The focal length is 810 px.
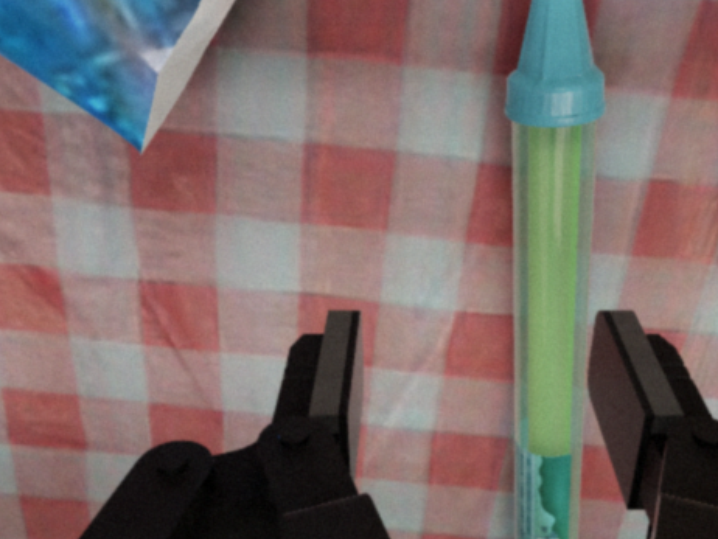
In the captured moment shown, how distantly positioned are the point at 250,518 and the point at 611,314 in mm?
82

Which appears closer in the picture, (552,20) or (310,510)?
(310,510)

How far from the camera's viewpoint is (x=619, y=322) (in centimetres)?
15.9

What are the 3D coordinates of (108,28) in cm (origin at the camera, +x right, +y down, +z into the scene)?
(-6.3, -6.1, 21.2)

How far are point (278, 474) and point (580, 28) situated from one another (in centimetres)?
17.6

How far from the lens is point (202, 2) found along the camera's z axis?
20.8 cm

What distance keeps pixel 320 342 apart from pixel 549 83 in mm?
126

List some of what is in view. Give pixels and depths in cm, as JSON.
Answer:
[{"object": "green toy water pump", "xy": [544, 312], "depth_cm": 28.2}]

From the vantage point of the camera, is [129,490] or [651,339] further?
[651,339]

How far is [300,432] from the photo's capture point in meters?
0.129

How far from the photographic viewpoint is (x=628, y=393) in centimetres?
14.4

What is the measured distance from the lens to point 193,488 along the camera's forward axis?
12.1 centimetres

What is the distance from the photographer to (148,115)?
0.740 ft

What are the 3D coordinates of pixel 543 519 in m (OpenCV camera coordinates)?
(0.076, 0.104, 0.329)

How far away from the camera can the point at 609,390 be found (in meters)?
0.156

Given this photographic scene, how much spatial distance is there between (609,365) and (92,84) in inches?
5.98

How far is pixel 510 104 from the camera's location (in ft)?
0.843

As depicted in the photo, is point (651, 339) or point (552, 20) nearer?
point (651, 339)
